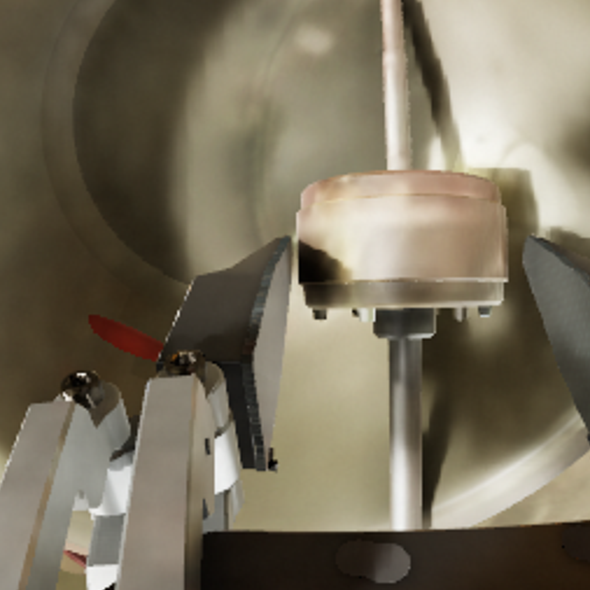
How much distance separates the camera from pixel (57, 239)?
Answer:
About 15 centimetres from the camera.
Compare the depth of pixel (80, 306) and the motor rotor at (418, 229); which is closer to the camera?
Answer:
The motor rotor at (418, 229) is closer to the camera.
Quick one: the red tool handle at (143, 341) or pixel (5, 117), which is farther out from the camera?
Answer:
Probably the red tool handle at (143, 341).
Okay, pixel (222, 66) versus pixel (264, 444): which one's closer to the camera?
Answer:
Should be pixel (264, 444).
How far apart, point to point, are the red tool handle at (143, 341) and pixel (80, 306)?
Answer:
~2 centimetres
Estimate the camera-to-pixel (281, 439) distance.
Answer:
Somewhere near 16 centimetres.
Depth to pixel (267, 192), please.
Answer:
17 centimetres, roughly.
